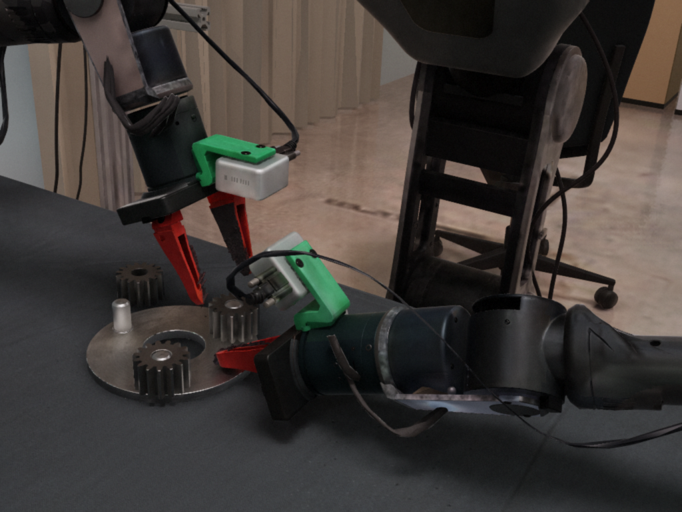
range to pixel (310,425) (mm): 592
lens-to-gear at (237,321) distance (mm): 672
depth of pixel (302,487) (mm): 533
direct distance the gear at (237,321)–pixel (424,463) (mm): 202
